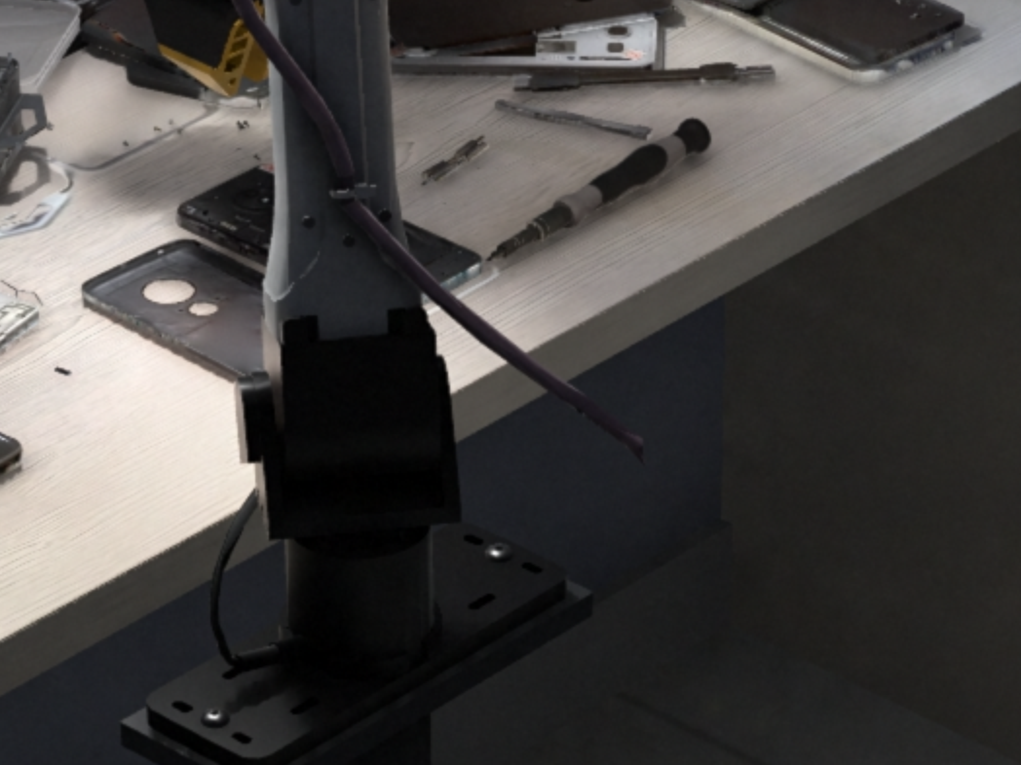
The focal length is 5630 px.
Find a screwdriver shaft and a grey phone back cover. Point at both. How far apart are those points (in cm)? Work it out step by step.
Screwdriver shaft: at (558, 84), depth ≈ 286.9 cm
Grey phone back cover: at (234, 292), depth ≈ 269.0 cm
Offset across the image ≈ 18.8 cm
Depth offset = 286.9 − 269.0 = 17.9 cm
Straight-line distance = √(offset across the image² + depth offset²) = √(18.8² + 17.9²) = 26.0 cm
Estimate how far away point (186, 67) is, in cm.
263.5
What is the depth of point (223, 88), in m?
2.638
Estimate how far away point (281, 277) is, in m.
2.341
